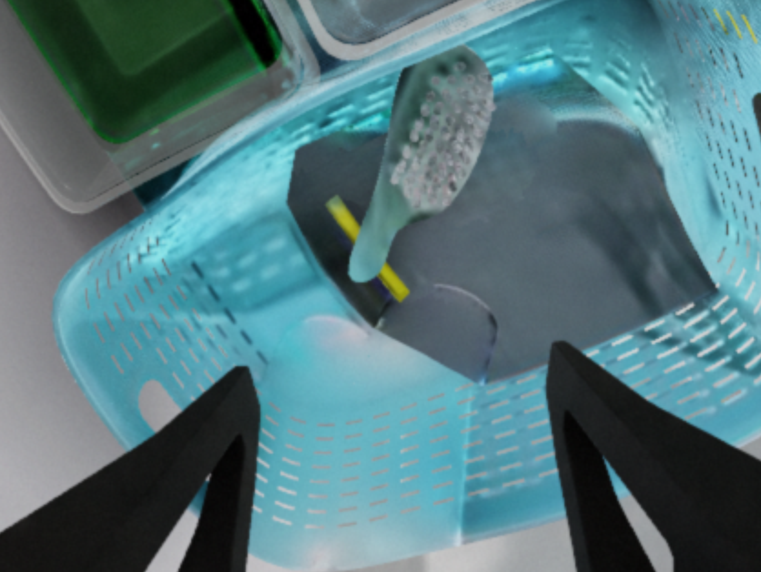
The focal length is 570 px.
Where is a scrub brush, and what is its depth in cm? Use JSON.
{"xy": [430, 104], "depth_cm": 20.5}
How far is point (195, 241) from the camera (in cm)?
25.1
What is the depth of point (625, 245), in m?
0.235
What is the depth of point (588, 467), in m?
0.100
